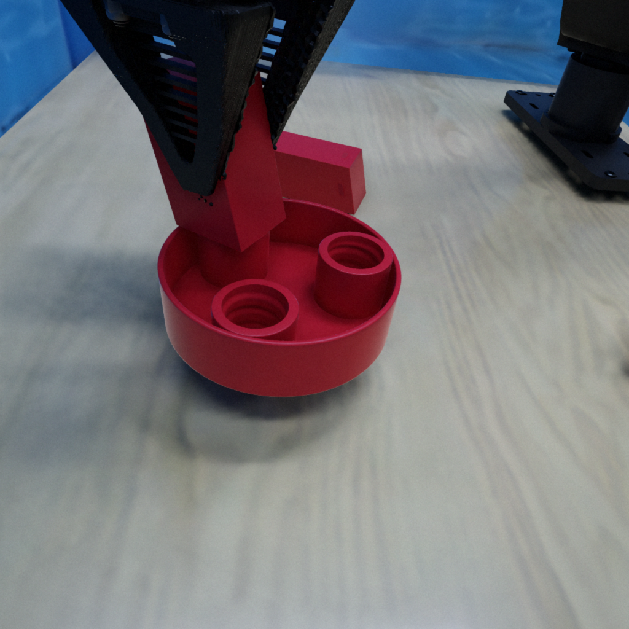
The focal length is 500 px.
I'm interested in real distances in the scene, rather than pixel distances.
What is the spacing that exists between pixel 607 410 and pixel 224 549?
0.192 metres

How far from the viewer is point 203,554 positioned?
0.179 metres

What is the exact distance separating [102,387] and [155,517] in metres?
0.070

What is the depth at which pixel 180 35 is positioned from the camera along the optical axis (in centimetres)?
14.2

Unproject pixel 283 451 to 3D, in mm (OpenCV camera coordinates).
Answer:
(-13, 58, 213)

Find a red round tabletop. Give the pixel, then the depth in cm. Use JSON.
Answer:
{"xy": [309, 311], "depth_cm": 22.6}

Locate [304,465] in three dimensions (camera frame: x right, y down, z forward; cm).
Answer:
(-0.4, 6.3, 20.9)

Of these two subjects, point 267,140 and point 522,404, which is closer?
point 267,140

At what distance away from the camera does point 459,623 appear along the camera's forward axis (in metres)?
0.171

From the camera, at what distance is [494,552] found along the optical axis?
0.190m

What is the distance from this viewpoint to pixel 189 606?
16.7 centimetres

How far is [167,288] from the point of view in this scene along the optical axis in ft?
0.627

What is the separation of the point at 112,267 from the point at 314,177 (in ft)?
0.486

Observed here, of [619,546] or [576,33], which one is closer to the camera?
[619,546]

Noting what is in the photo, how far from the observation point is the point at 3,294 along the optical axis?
0.268m

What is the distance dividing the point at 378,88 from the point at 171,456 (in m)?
0.499

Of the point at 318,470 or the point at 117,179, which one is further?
the point at 117,179

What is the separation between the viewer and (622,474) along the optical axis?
22.1 cm
